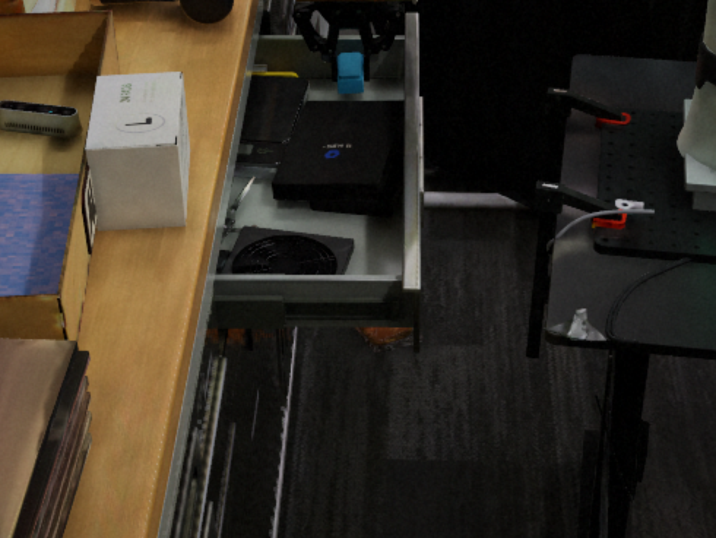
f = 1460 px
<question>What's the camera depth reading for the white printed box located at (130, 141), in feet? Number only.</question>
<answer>4</answer>
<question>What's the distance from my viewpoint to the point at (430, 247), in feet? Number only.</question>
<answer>10</answer>
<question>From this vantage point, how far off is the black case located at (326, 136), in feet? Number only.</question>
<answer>6</answer>
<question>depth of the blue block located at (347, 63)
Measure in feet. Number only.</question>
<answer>6</answer>
